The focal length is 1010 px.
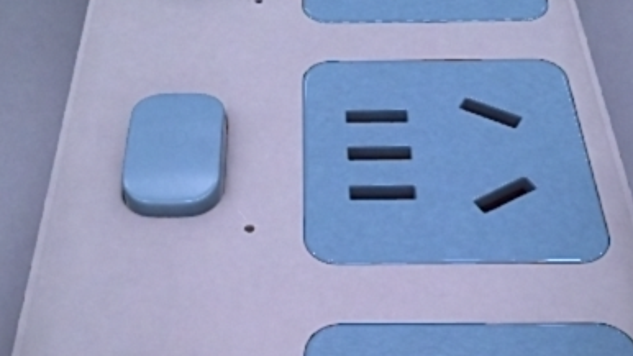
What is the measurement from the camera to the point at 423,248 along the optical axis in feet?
0.366

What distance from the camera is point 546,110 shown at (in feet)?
0.415

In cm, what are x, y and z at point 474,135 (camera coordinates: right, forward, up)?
(1.9, 12.4, 0.5)

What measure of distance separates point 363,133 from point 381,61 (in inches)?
0.54

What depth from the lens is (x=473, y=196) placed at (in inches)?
4.60

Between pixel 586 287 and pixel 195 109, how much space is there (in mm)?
50

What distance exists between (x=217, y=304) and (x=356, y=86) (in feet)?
0.123

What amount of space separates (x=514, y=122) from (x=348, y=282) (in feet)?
0.110

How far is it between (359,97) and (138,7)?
0.116 ft

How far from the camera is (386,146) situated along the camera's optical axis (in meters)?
0.122

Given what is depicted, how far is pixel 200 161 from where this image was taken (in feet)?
0.383

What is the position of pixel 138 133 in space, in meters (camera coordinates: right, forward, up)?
(-0.021, 0.120, 0.005)

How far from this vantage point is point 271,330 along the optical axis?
4.11 inches

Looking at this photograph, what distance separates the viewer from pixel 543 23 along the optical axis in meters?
0.138

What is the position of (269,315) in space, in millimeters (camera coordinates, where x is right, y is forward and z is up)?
(-5, 106, -14)

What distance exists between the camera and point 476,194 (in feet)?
0.384

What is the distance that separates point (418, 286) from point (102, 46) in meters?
0.056

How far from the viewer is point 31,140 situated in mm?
163
